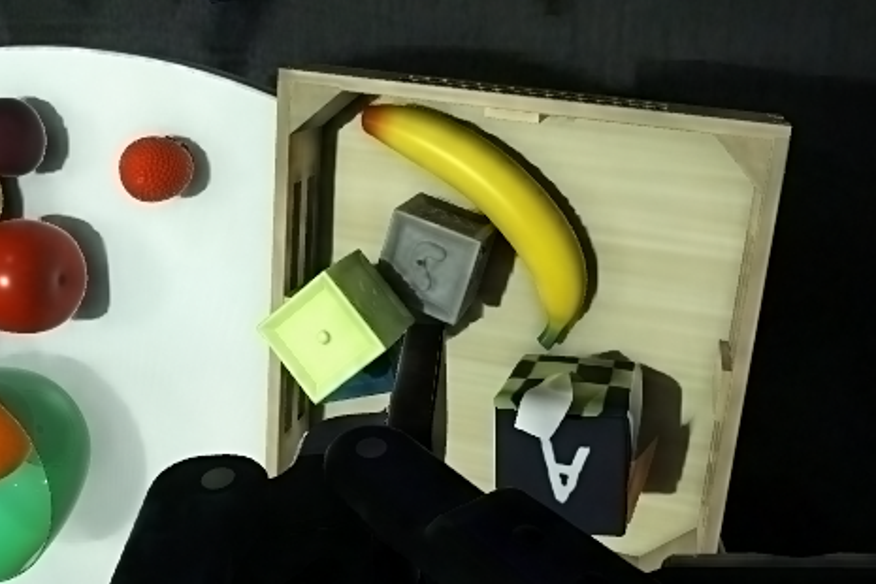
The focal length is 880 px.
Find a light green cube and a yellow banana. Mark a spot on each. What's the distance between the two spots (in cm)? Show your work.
Light green cube: at (319, 323), depth ≈ 47.0 cm
Yellow banana: at (460, 164), depth ≈ 50.4 cm
Gap in the image plane ≈ 11.5 cm
Depth gap = 50.4 - 47.0 = 3.4 cm
Distance = √(gap in the image plane² + depth gap²) = √(11.5² + 3.4²) = 12.0 cm
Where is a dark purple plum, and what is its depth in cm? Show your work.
Position in the image: (16, 129)
Edge pixels: (2, 97), (2, 176)
Span in the image = 176 - 97 = 79 px
Actual span ≈ 5.2 cm
Depth = focal length × actual span / span in the image = 880 × 5.2 / 79 = 57.9 cm
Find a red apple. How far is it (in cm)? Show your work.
Position in the image: (27, 292)
Edge pixels: (19, 218), (19, 333)
Span in the image = 333 - 218 = 115 px
Actual span ≈ 7.6 cm
Depth = focal length × actual span / span in the image = 880 × 7.6 / 115 = 58.2 cm
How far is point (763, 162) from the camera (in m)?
0.45
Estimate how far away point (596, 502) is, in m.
0.48
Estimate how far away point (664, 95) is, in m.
1.23
